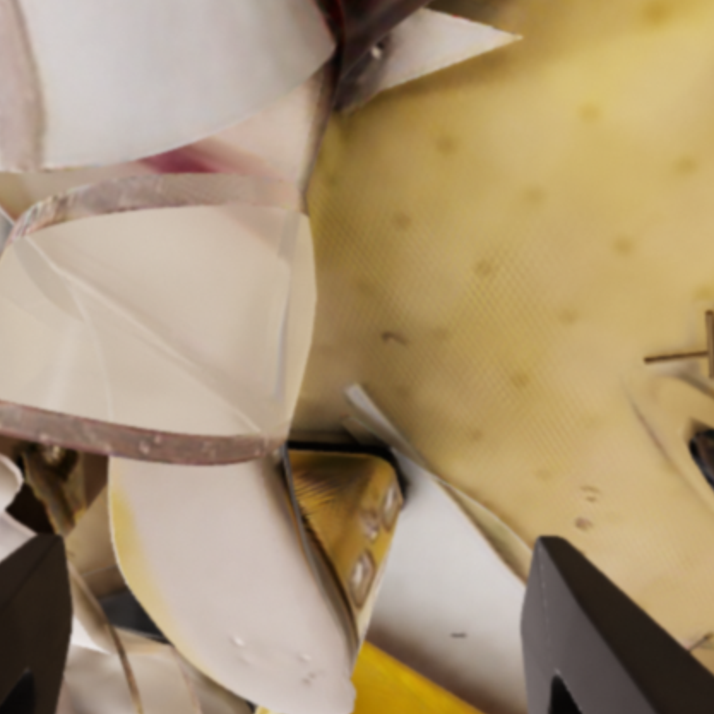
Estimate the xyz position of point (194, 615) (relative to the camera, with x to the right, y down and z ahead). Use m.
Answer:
(-0.046, 0.072, 0.270)

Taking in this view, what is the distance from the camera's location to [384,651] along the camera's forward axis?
0.356 m

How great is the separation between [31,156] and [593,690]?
13.5 centimetres

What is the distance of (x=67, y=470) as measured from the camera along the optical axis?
0.937 feet

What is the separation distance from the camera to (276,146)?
0.196 meters

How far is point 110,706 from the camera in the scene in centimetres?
42.1

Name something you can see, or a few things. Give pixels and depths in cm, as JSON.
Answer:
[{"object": "white sandal", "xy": [194, 108], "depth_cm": 16.5}]

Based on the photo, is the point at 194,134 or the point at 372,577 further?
the point at 372,577

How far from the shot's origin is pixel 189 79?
0.164 m

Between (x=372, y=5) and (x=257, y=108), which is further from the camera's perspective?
(x=372, y=5)

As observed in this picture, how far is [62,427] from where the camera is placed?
0.164m

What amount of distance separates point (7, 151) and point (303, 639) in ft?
0.483

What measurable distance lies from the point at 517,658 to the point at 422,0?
0.740 ft

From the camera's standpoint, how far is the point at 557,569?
9.9 cm

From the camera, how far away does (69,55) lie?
164 millimetres

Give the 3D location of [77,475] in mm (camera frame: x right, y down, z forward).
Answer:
(-85, 36, 290)

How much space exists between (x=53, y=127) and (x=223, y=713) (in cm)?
29.4

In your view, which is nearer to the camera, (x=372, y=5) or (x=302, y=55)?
(x=302, y=55)
